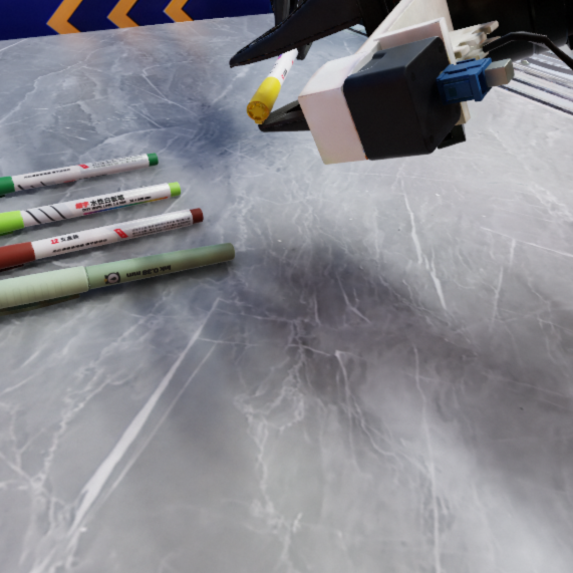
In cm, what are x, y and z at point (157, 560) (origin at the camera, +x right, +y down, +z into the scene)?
(-4.2, 8.8, 19.2)

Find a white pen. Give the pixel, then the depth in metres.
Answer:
(133, 198), 0.377 metres

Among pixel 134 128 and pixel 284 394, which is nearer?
pixel 284 394

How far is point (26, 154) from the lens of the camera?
44.5cm

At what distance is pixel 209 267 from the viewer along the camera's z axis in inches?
12.89

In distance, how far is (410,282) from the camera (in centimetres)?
32.1

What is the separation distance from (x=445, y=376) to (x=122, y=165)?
270 mm

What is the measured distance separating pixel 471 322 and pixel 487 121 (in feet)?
0.935

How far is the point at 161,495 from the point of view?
211 millimetres

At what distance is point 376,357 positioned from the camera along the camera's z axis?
0.273 metres

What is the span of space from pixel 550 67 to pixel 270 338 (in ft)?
1.675

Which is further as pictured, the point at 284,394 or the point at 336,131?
the point at 284,394

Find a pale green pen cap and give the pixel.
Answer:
(19,301)

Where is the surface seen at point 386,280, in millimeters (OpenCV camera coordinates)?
(54, -3, 322)

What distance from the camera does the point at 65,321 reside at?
0.287 metres

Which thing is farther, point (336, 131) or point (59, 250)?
point (59, 250)

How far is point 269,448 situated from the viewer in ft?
0.752

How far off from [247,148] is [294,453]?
0.292 m

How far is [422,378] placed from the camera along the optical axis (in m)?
0.263
